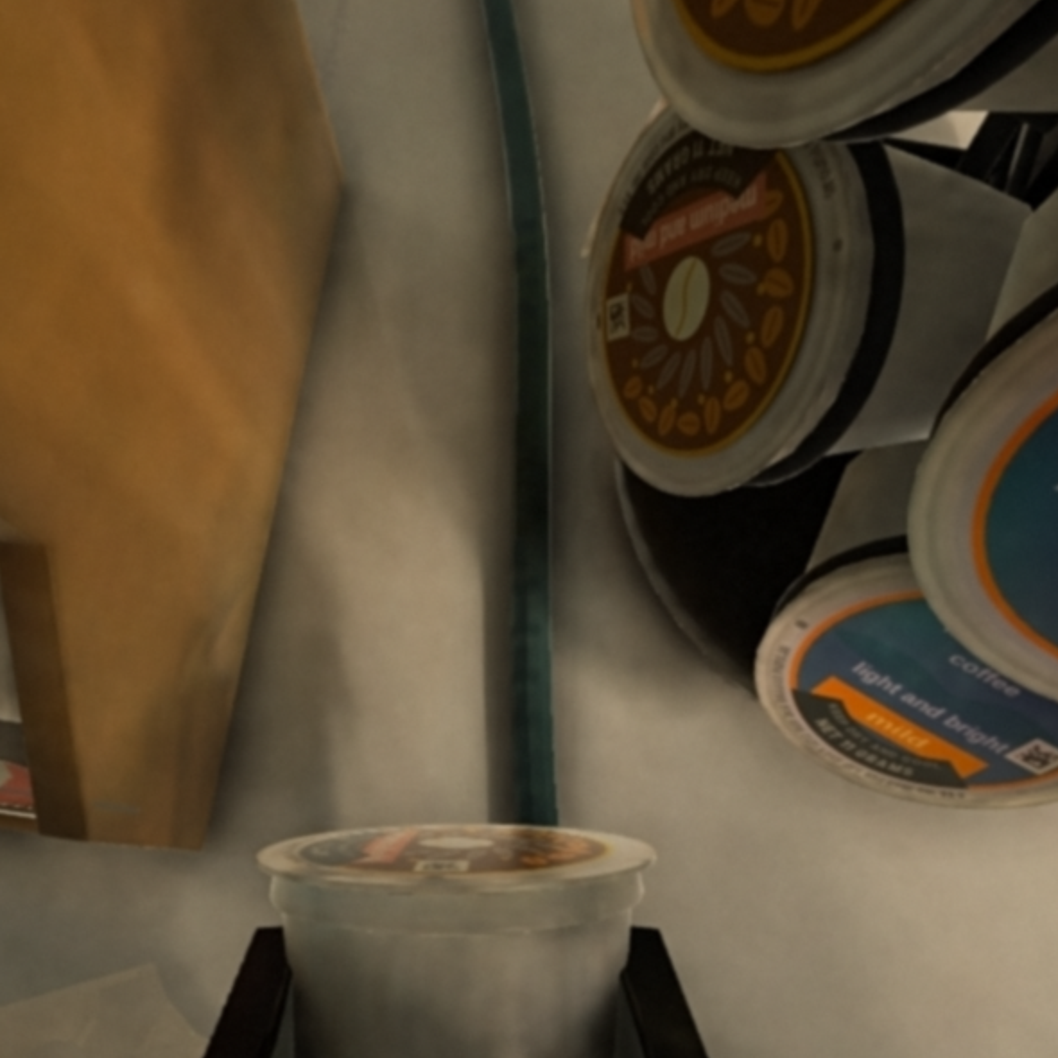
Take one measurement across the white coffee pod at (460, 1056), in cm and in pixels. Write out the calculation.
Real size ≈ 3.6 cm
Endpoints: (294, 1056), (612, 1056)
Size in the image = 612 − 294 = 318 px
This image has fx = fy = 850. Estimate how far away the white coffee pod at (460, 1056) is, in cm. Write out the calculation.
Depth = focal length × real size ÷ size in the image = 850 × 3.6 ÷ 318 = 9.6 cm
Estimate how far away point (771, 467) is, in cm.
10.8
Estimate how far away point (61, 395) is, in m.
0.117
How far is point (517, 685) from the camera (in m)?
0.176
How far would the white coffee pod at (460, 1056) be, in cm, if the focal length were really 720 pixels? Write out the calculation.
Depth = focal length × real size ÷ size in the image = 720 × 3.6 ÷ 318 = 8.2 cm
